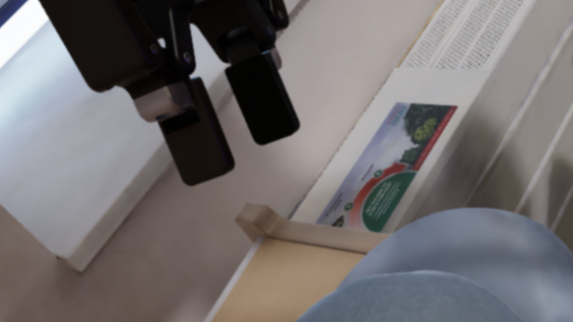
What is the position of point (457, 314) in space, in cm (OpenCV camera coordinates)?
(8.1, 7.3, 40.0)

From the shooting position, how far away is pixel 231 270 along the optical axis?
2.574ft

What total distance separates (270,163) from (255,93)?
43.1 centimetres

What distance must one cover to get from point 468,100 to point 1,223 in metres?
0.43

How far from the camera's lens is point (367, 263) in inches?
21.41

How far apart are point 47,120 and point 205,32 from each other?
1.661ft

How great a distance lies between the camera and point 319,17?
0.83m

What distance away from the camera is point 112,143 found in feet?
2.42

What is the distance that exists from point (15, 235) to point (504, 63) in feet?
1.61

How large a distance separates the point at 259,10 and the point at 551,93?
0.62 metres

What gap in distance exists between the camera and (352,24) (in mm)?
865

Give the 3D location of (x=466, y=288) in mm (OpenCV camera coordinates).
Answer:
(89, 63, 421)

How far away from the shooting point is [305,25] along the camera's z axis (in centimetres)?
81.9

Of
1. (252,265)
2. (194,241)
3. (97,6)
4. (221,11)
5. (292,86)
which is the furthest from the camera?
(292,86)

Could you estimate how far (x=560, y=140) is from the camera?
0.93m

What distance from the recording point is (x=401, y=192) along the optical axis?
0.77 meters

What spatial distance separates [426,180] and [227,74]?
1.383 feet

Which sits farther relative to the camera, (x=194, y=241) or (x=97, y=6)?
(x=194, y=241)

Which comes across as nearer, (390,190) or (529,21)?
(390,190)

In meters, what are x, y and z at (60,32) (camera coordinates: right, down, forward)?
(-0.077, -0.044, 0.294)

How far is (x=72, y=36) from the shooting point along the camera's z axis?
293 millimetres

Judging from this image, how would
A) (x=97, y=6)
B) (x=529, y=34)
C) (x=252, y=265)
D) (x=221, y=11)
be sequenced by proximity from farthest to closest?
1. (x=529, y=34)
2. (x=252, y=265)
3. (x=221, y=11)
4. (x=97, y=6)

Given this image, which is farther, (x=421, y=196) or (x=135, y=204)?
(x=421, y=196)
